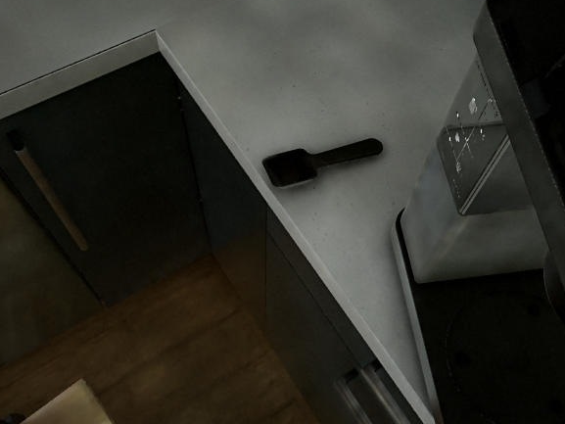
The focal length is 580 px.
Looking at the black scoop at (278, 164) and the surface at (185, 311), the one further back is the surface at (185, 311).
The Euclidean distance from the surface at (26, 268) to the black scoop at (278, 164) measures 66 centimetres.
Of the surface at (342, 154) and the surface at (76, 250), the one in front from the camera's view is the surface at (342, 154).
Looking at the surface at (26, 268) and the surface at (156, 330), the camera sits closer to the surface at (26, 268).
